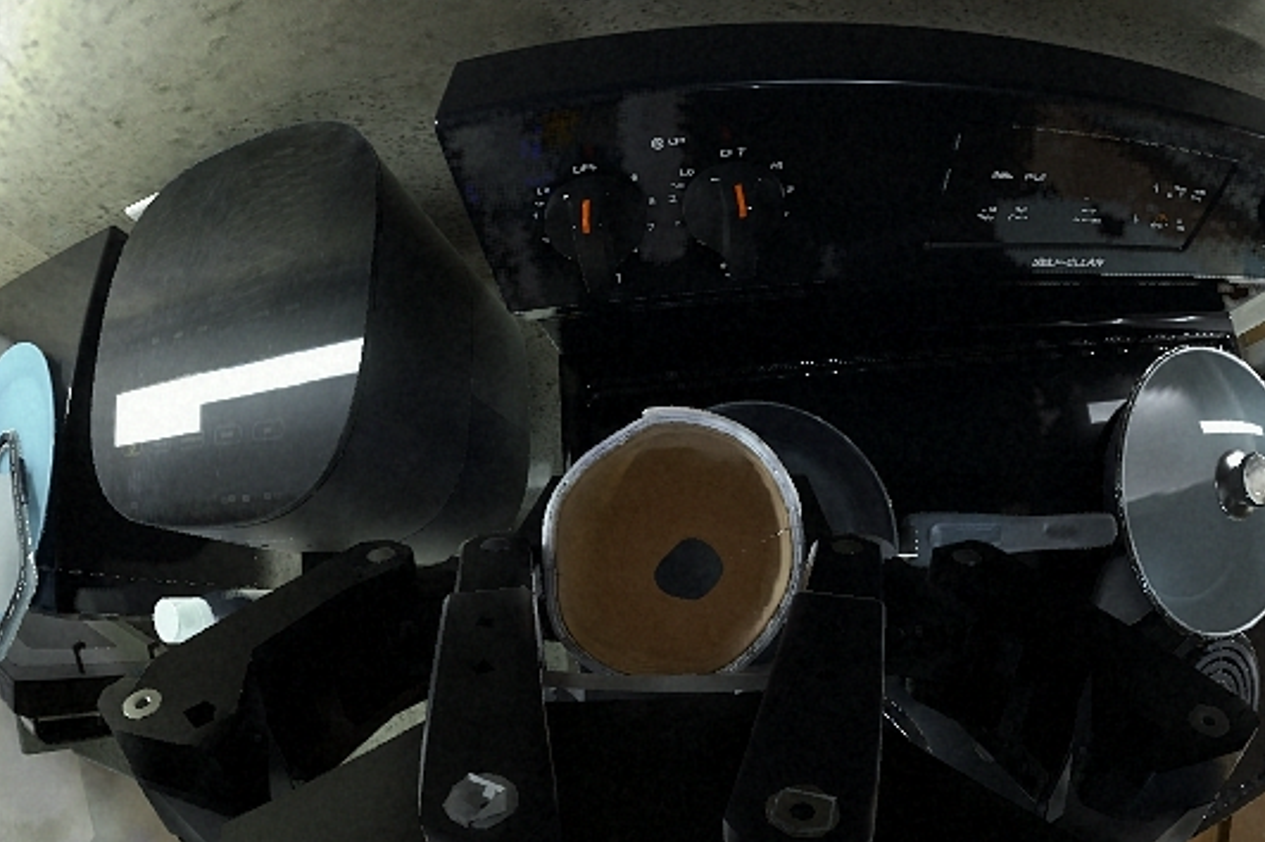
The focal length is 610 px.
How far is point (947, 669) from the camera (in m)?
0.087
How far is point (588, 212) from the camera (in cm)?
26.9
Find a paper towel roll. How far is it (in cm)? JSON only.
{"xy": [602, 562], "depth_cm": 14.7}
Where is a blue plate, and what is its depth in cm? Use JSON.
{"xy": [27, 386], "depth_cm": 27.8}
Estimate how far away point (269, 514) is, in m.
0.250
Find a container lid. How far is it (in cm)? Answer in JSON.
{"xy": [22, 491], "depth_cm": 24.1}
